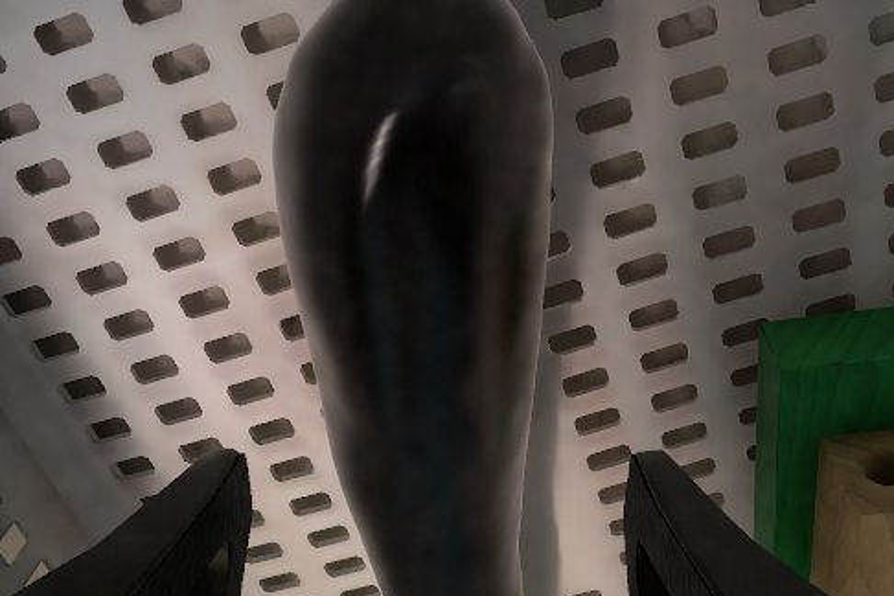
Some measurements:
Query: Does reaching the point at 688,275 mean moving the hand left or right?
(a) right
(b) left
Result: a
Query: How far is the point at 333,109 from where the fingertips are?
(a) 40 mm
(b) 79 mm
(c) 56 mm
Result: c
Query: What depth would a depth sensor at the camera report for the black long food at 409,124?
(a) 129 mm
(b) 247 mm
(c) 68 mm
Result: a
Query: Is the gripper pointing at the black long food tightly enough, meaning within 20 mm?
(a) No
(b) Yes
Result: a
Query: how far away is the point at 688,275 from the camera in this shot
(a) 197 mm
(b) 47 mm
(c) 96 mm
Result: a
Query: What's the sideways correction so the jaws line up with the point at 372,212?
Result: 7 mm left.
